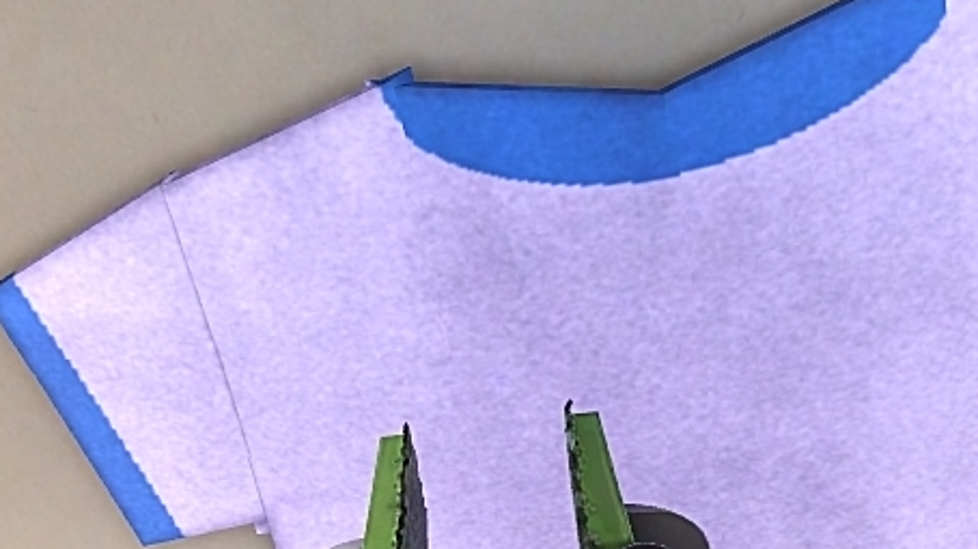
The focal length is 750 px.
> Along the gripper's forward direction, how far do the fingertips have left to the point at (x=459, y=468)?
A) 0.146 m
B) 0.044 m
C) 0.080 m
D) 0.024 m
C
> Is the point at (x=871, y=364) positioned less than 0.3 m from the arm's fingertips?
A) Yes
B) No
A
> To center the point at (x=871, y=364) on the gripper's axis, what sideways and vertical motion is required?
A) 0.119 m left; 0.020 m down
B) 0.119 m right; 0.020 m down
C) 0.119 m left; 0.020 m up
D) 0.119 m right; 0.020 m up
B
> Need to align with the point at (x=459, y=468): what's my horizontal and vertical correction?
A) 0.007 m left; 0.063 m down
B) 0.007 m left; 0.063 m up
A
